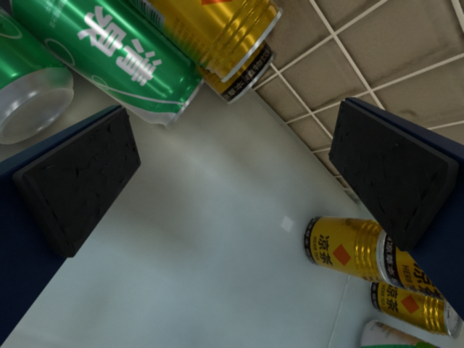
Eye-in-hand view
Report the distance the gold can @ <335, 234> lies ahead of the fingertips along the gripper's heading. (in cm) Leave out the unit.
Answer:
9.2
In this image, is the surface at <310, 241> less than 10 cm from the tips of the fingers? (Y/N)
Answer:
N
Give the along-axis distance from the fingertip plane to the surface at <264, 47>. (in cm) Leave out the unit.
Answer:
13.9
What is the distance that the fingertips are from the surface at <313, 232>? (in cm) Leave out the unit.
Answer:
22.6
Does the direction the gripper faces take it within 2.1 cm of the surface at <264, 47>? (Y/N)
Answer:
N
What translation, sideways and vertical only, points the jaws at the gold can @ <335, 234>? (in cm)
Answer:
right by 11.5, down by 15.4
